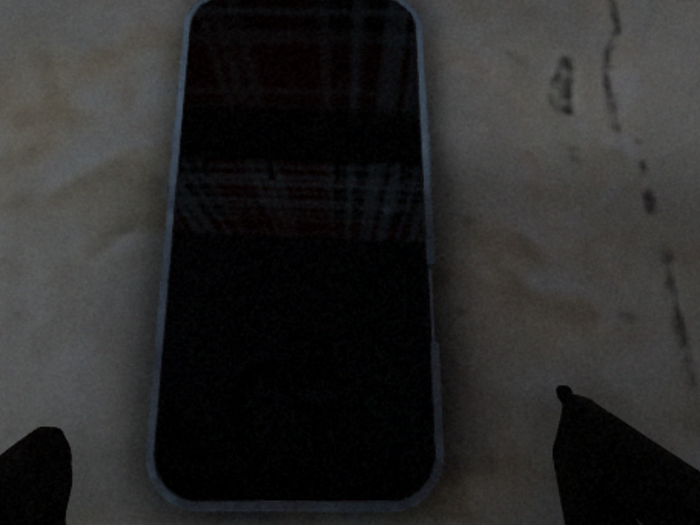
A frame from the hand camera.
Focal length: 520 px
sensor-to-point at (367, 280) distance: 0.14 meters
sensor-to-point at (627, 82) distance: 0.18 meters
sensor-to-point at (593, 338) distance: 0.16 meters
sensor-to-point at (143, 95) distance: 0.16 meters
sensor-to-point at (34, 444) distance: 0.09 meters
